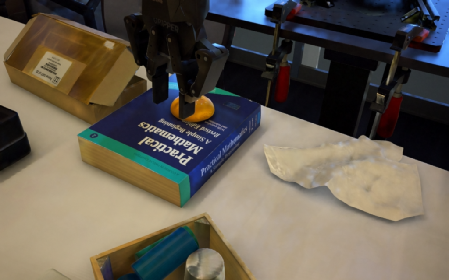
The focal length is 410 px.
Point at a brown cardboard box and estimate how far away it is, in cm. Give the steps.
Position in the image: (44, 54)
Edge pixels: (57, 106), (97, 30)
Apparent span = √((97 - 57)² + (106 - 30)²) = 86 px
True span ≈ 15.7 cm
Depth = focal length × true span / apparent span = 410 × 15.7 / 86 = 74.8 cm
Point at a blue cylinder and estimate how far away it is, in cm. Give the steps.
Position in the image: (173, 254)
Edge pixels: (139, 278), (192, 237)
Apparent span = √((192 - 139)² + (278 - 237)²) = 67 px
True span ≈ 6.1 cm
Depth = focal length × true span / apparent span = 410 × 6.1 / 67 = 37.3 cm
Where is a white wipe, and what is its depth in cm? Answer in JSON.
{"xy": [340, 171], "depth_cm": 58.1}
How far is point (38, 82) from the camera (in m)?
0.735
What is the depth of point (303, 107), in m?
2.244
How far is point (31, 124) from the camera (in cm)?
69.2
